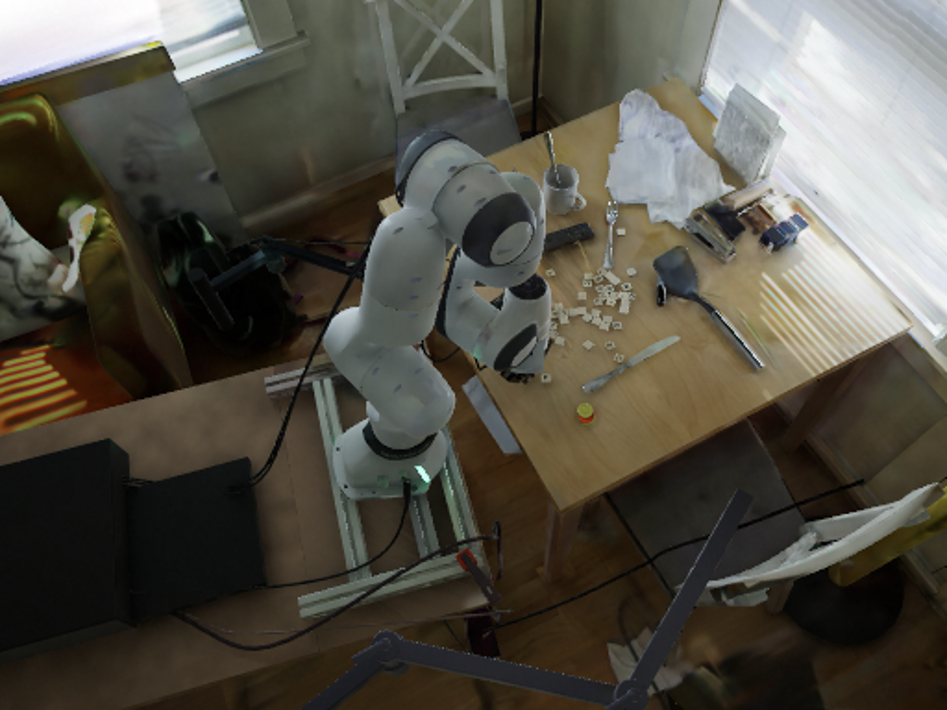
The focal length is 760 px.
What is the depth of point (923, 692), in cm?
198.3
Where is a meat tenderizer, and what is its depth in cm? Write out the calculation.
Pixel: (777, 230)
Opposite edges: (744, 188), (790, 241)
Size in the image = √((790 − 744)² + (241 − 188)²) = 70 px
Physical size ≈ 17.2 cm
Distance from the camera = focal length × physical size / size in the image = 760 × 17.2 / 70 = 186.7 cm
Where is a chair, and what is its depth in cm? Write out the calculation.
Pixel: (485, 124)
Opposite edges: (392, 91), (506, 78)
Size in the image = √((506 − 392)² + (91 − 78)²) = 115 px
Physical size ≈ 36.9 cm
Distance from the camera = focal length × physical size / size in the image = 760 × 36.9 / 115 = 243.9 cm
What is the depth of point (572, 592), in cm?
216.5
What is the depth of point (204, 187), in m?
2.585
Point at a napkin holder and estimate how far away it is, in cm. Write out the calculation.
Pixel: (750, 126)
Opposite edges: (719, 117), (776, 159)
Size in the image = √((776 − 719)² + (159 − 117)²) = 71 px
Physical size ≈ 17.6 cm
Distance from the camera = focal length × physical size / size in the image = 760 × 17.6 / 71 = 188.4 cm
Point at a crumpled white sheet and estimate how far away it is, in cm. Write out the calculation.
Pixel: (646, 122)
Opposite edges: (619, 113), (685, 125)
Size in the image = √((685 − 619)² + (125 − 113)²) = 67 px
Physical size ≈ 17.4 cm
Distance from the camera = focal length × physical size / size in the image = 760 × 17.4 / 67 = 197.4 cm
